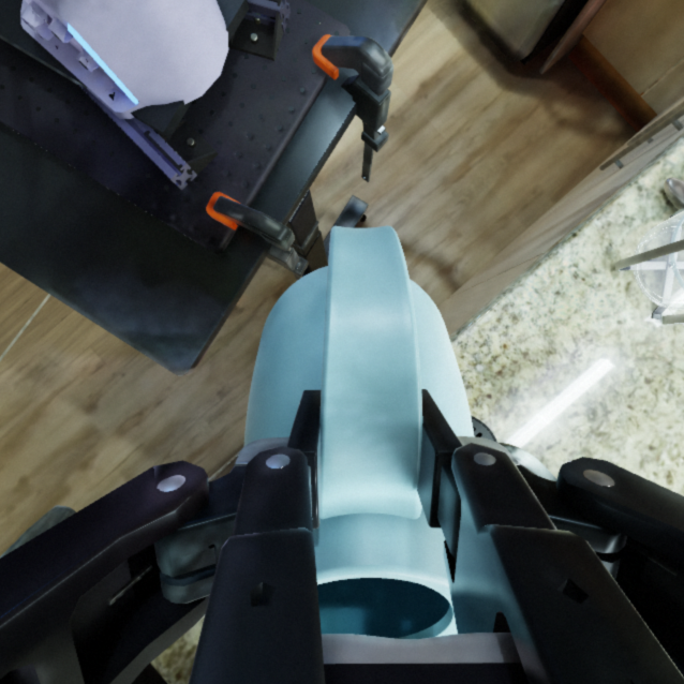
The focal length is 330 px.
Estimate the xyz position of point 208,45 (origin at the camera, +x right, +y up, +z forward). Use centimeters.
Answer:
(-13.4, 29.8, 32.8)

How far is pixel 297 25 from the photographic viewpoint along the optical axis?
37.9 cm

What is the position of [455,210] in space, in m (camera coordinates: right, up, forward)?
(0.444, 0.514, 1.280)

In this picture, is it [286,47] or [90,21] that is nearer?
[90,21]

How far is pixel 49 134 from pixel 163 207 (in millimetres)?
160

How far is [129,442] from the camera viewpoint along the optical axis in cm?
128.5

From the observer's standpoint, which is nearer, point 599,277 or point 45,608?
point 45,608

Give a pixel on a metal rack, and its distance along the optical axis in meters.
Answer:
(662, 250), 0.332 meters

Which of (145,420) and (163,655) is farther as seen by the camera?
(145,420)

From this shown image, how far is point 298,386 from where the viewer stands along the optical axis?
133 mm

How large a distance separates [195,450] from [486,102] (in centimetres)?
178.6

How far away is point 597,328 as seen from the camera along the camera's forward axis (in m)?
0.400

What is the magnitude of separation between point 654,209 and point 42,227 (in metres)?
0.749

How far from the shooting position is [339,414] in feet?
0.273

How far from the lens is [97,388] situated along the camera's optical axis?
4.233 ft

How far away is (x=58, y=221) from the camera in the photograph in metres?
0.396

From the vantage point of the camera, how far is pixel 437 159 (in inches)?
50.57

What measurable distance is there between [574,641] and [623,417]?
0.493m
